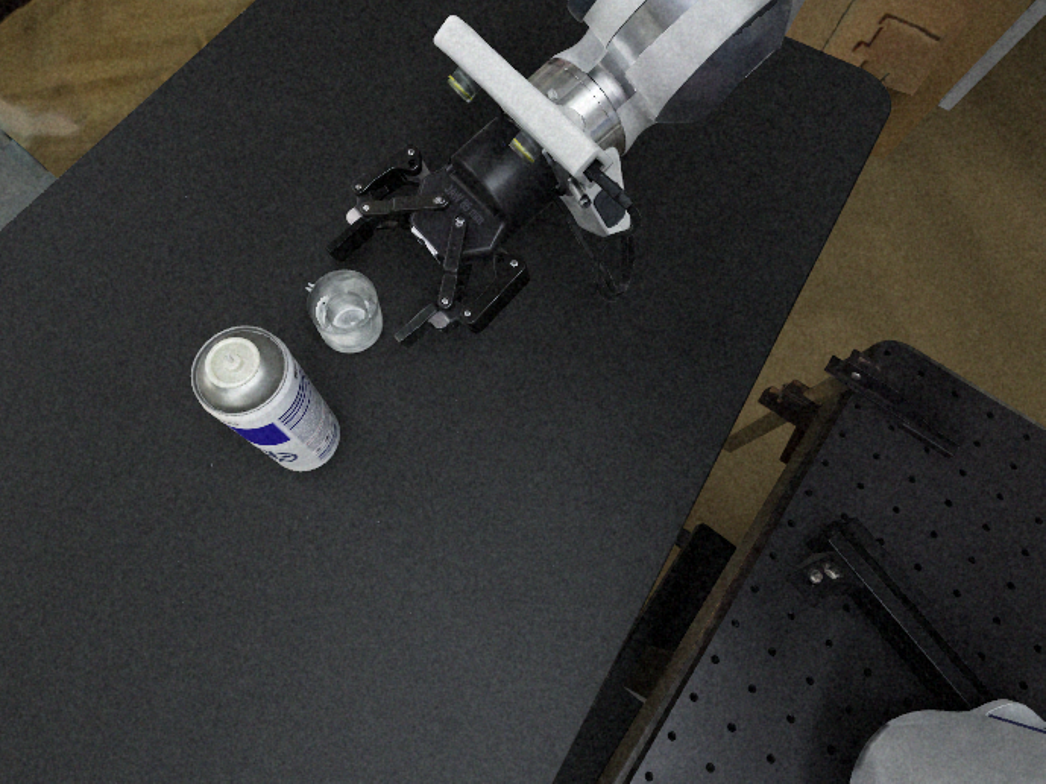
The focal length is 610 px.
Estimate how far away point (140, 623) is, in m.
0.47
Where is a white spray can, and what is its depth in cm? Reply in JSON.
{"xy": [233, 383], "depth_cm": 34.7}
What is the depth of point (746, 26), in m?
0.32
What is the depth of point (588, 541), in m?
0.49
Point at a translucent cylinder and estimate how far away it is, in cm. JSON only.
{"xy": [359, 328], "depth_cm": 50.7}
